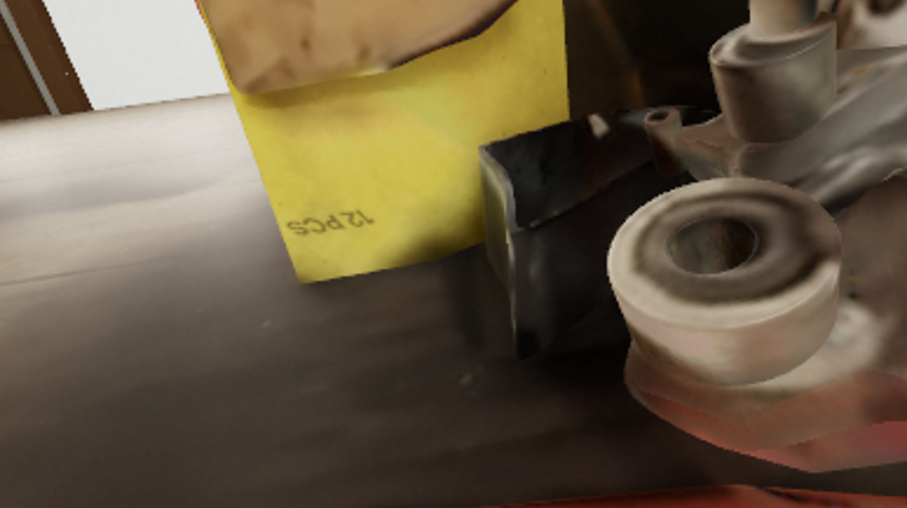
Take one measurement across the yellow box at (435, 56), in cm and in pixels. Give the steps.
Actual span ≈ 17.2 cm
Endpoints: (229, 93), (564, 34)
Apparent span = √((564 − 229)² + (93 − 34)²) = 340 px
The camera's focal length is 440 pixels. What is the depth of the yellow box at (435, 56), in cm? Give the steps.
Depth = focal length × actual span ÷ apparent span = 440 × 17.2 ÷ 340 = 22.3 cm
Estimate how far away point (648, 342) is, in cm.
8.7
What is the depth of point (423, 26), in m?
0.189
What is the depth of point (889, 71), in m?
0.107
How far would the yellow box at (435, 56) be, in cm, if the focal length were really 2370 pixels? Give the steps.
Depth = focal length × actual span ÷ apparent span = 2370 × 17.2 ÷ 340 = 119.9 cm
